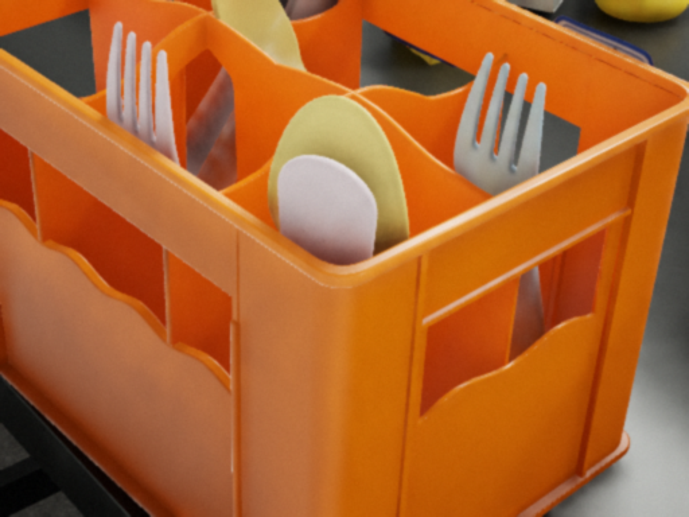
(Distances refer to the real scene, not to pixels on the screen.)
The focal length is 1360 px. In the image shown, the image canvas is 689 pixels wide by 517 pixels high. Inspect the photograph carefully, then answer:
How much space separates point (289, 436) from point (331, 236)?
5.8 centimetres

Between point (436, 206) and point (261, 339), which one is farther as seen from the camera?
point (436, 206)

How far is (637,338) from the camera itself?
1.285 feet

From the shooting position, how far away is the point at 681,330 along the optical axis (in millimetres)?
480

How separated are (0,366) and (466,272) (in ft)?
0.626

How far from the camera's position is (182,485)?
37.8cm

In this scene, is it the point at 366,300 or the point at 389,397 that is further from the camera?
the point at 389,397

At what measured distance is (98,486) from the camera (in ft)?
1.342

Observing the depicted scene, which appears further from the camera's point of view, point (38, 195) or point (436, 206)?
point (38, 195)

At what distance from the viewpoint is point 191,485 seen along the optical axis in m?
0.373

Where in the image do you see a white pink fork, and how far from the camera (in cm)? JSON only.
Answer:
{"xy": [131, 117], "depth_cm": 32.4}

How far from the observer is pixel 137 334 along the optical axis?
0.363 metres

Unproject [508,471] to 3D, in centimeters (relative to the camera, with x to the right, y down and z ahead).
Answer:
(4.5, 5.9, 37.7)

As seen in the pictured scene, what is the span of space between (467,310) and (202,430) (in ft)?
0.250

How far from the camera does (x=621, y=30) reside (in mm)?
679

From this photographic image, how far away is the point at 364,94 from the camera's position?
35.9cm

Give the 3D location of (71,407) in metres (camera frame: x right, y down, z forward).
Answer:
(-0.084, 0.046, 0.416)

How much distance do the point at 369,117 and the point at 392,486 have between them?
0.099 metres
